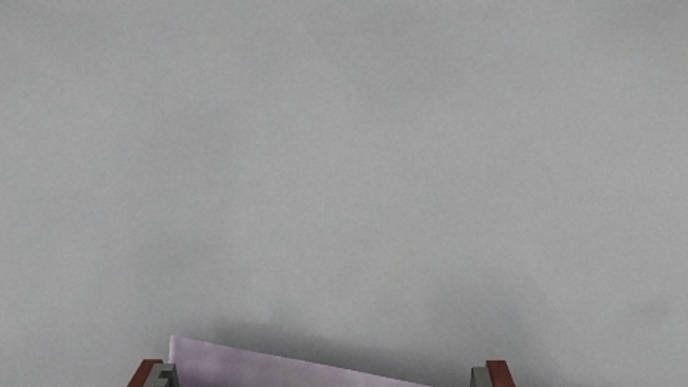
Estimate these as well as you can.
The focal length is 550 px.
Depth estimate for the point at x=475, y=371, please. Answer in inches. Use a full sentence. From the lens, the point at x=475, y=371 is about 4.2 inches away.
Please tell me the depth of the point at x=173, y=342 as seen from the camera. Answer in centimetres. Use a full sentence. Along the camera's viewing axis, the point at x=173, y=342 is 15.1 centimetres out.
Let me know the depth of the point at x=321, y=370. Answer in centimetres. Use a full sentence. The camera sees the point at x=321, y=370 at a depth of 14.2 centimetres.
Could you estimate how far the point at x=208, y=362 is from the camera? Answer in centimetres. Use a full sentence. In this image, the depth of the point at x=208, y=362 is roughly 14.3 centimetres.
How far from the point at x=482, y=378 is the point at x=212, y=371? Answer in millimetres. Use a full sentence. From the point at x=212, y=371 to the point at x=482, y=378 it is 71 millimetres.
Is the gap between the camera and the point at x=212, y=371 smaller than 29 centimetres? yes
